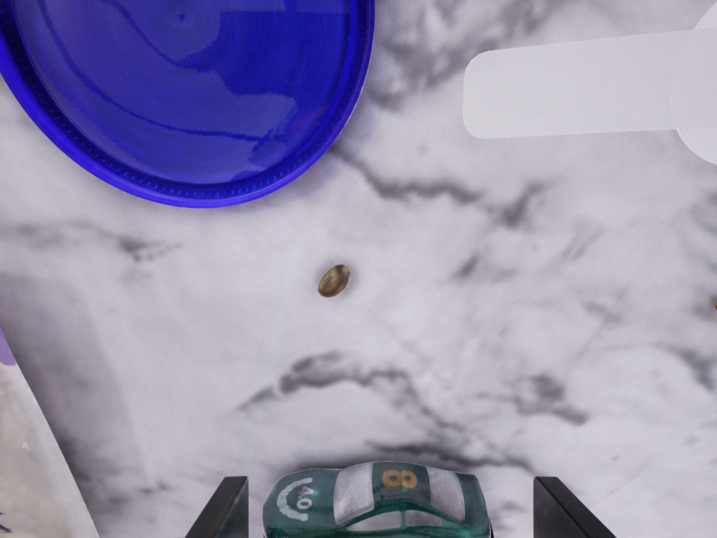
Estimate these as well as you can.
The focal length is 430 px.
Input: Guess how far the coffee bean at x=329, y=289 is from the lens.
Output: About 4.8 inches
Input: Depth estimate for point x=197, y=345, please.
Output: About 5.3 inches
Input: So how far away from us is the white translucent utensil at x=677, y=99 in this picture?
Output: About 3.0 inches
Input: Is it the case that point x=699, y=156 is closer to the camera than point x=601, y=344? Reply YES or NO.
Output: YES
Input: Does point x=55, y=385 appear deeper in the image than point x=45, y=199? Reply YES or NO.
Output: YES
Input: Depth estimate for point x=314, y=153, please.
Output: About 4.3 inches
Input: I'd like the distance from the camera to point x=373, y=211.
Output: About 4.6 inches
